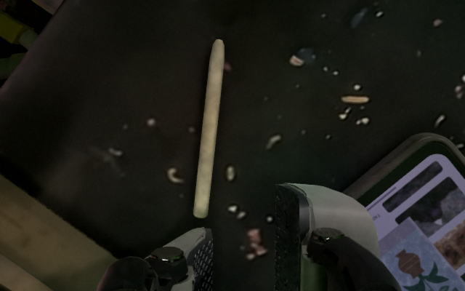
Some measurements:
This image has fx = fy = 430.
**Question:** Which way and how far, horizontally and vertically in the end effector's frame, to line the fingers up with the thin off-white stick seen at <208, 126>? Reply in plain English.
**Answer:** Go 1.3 centimetres to the left and 4.2 centimetres up.

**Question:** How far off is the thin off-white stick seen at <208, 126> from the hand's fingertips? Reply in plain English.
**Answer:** It measures 4.8 centimetres.

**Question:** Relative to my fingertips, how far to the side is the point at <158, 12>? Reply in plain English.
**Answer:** About 3.3 centimetres to the left, I think.

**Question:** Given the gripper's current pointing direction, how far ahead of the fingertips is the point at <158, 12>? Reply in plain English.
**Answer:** Approximately 2.6 centimetres.

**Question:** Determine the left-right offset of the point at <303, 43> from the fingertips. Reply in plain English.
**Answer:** From here, 2.5 centimetres to the right.

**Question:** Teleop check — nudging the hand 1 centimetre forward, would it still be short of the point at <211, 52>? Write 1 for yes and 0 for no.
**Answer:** 1

